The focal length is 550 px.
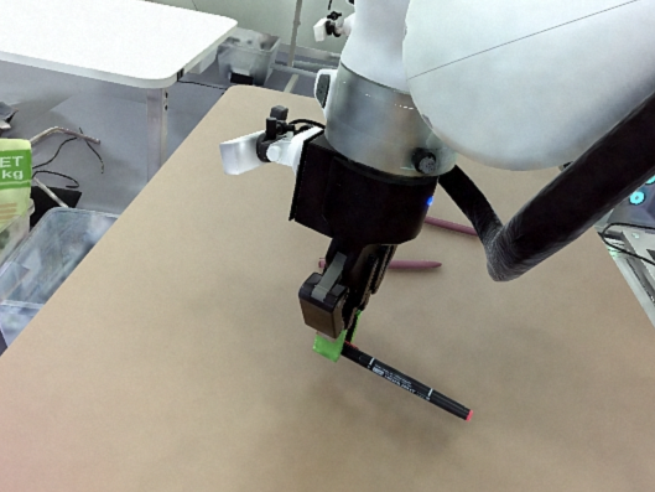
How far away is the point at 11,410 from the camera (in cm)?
38.3

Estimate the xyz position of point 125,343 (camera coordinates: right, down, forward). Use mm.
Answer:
(-168, 81, 454)

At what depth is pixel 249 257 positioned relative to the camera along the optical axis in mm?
586

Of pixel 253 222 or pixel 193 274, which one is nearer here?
pixel 193 274

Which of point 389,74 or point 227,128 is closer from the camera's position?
point 389,74

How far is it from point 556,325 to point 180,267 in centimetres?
39.3

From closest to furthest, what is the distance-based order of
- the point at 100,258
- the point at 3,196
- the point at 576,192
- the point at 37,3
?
the point at 576,192, the point at 100,258, the point at 37,3, the point at 3,196

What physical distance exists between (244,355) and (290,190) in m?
0.309

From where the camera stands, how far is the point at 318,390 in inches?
17.71

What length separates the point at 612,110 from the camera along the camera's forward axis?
0.583 ft

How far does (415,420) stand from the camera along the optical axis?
0.443 meters

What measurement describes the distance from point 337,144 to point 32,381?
28.8 centimetres

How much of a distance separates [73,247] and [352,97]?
161.4cm

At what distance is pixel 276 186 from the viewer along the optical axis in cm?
72.9

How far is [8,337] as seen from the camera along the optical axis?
4.522 feet

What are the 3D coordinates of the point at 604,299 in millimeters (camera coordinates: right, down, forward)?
(317, 61, 641)

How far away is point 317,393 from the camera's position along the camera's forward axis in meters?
0.447
